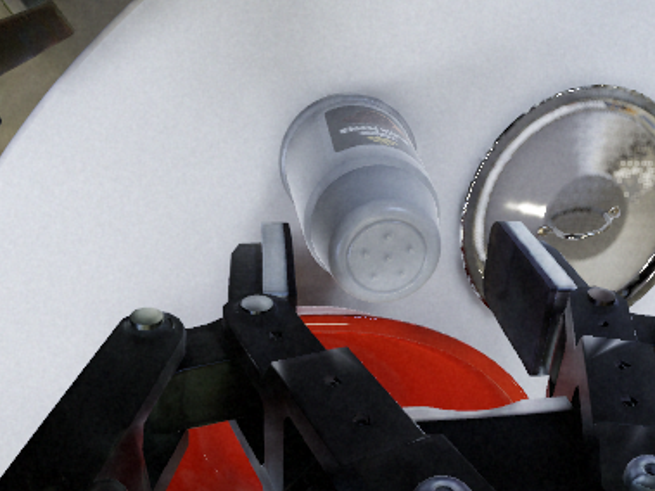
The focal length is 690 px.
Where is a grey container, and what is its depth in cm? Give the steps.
Location: (349, 153)
Edges: (300, 223), (426, 172)
Apparent size = sqrt((426 - 300)**2 + (223 - 172)**2) = 136 px
Physical size ~ 3.5 cm
Distance from the camera = focal length * physical size / apparent size = 690 * 3.5 / 136 = 17.8 cm
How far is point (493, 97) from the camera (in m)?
0.221
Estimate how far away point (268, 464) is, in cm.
10.3
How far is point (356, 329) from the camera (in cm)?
18.5
